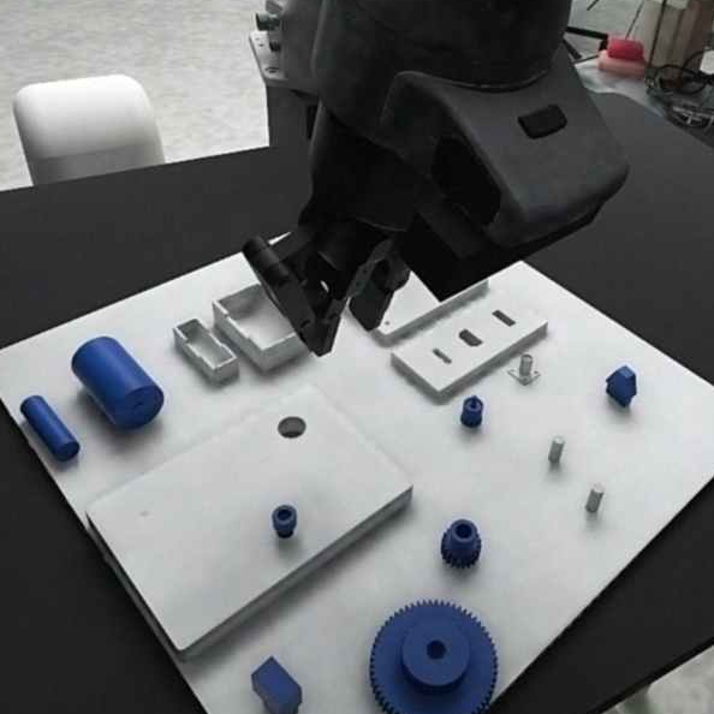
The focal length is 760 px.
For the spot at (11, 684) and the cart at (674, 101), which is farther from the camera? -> the cart at (674, 101)
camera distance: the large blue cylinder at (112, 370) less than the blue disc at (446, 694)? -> no
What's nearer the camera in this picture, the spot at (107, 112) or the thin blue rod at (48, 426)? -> the thin blue rod at (48, 426)
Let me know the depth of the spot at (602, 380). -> 53.9 centimetres
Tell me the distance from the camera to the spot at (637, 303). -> 61.2 centimetres
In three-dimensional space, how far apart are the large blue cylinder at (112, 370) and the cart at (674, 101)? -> 155.6 centimetres
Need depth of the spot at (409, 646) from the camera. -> 38.4 centimetres
